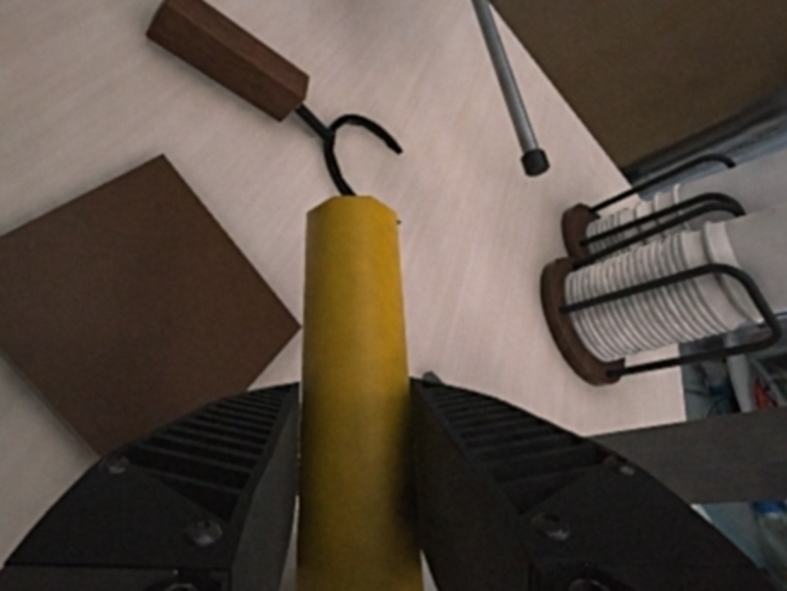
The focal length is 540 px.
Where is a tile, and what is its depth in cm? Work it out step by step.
Pixel: (114, 331)
Endpoints: (24, 383), (221, 225)
Apparent size = sqrt((221 - 24)**2 + (383 - 225)**2) = 253 px
Physical size ~ 9.9 cm
Depth = focal length * physical size / apparent size = 540 * 9.9 / 253 = 21.1 cm
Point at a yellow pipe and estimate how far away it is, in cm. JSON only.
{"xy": [355, 494], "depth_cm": 9.4}
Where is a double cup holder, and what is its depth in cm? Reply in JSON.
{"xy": [552, 292], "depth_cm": 41.5}
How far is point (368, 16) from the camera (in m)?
0.419
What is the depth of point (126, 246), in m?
0.209
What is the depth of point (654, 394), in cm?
49.2
